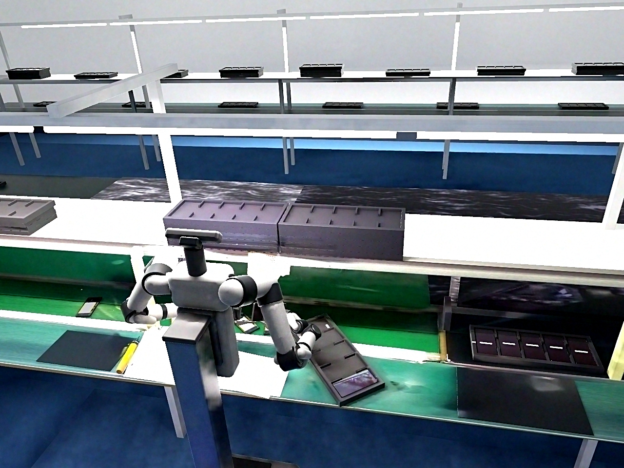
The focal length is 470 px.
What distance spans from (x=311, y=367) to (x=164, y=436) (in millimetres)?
1146

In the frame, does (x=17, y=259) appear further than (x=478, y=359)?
Yes

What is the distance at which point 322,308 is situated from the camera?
7.725ft

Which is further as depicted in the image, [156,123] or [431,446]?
[431,446]

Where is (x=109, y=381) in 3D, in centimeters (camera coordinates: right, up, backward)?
(-126.5, -92.4, -296.5)

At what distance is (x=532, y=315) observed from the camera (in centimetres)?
221.5

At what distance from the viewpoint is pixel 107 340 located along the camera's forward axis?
218.1 centimetres

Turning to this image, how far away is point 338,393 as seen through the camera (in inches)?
71.36

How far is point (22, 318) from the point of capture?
235.4 cm

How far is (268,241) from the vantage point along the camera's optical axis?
75.66 inches

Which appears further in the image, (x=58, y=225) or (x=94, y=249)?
(x=58, y=225)

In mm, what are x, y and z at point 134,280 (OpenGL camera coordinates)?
(-967, -254, -2590)

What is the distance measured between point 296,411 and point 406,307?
3.080 feet

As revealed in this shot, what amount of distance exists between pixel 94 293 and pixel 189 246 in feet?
4.604

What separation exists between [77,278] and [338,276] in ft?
4.855

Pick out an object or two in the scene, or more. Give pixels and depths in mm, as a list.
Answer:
- black mat [537,398]: 1783 mm
- shelf [465,250]: 1899 mm
- opened phone [90,304]: 2449 mm
- black tray [342,358]: 1991 mm

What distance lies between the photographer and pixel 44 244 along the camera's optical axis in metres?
2.160

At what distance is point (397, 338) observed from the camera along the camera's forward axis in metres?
2.141
